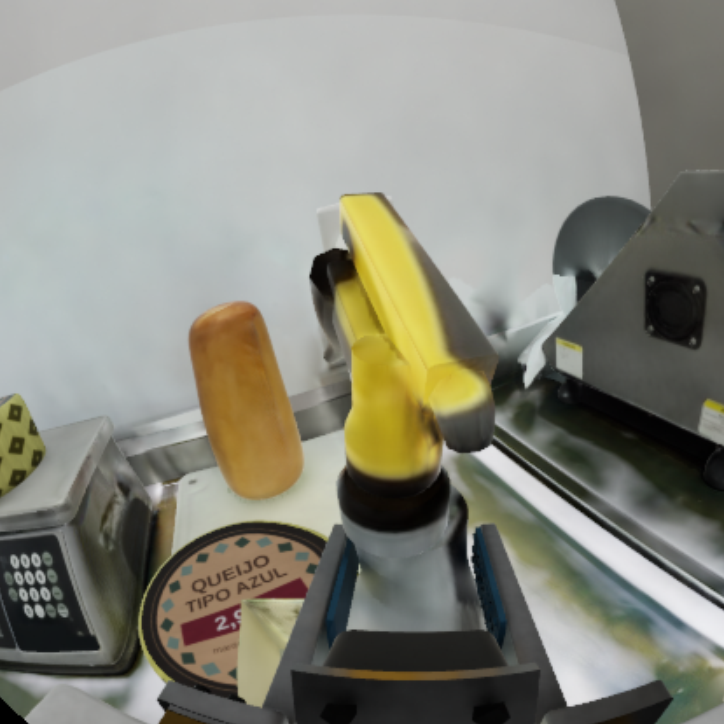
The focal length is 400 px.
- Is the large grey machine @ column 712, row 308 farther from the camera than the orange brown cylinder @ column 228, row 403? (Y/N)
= N
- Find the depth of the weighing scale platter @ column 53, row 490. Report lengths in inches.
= 13.3
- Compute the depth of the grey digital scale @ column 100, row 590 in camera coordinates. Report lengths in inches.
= 12.4
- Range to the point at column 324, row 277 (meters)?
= 0.122
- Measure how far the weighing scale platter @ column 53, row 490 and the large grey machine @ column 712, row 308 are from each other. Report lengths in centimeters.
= 74.1
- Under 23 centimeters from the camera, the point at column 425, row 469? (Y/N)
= Y
